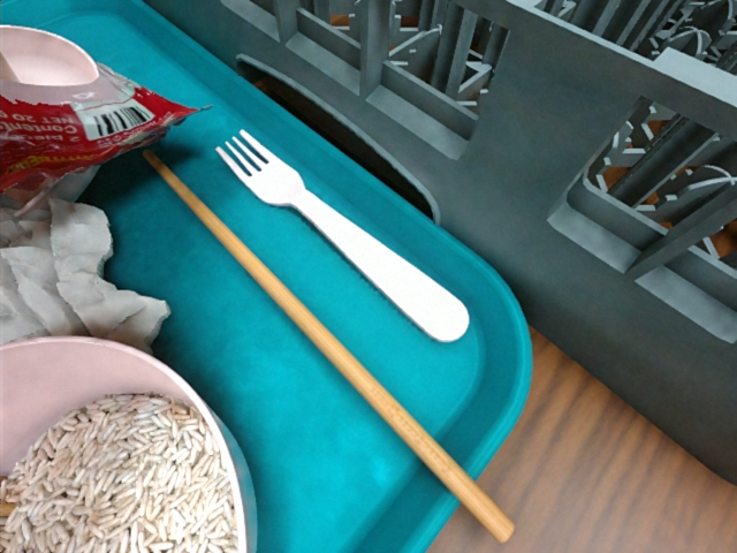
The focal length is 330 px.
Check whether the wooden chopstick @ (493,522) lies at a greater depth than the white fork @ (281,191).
Nope.
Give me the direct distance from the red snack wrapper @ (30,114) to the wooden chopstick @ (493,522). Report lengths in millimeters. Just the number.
241
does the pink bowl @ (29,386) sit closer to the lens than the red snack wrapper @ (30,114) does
Yep.
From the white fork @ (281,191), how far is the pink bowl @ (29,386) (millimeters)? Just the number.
123
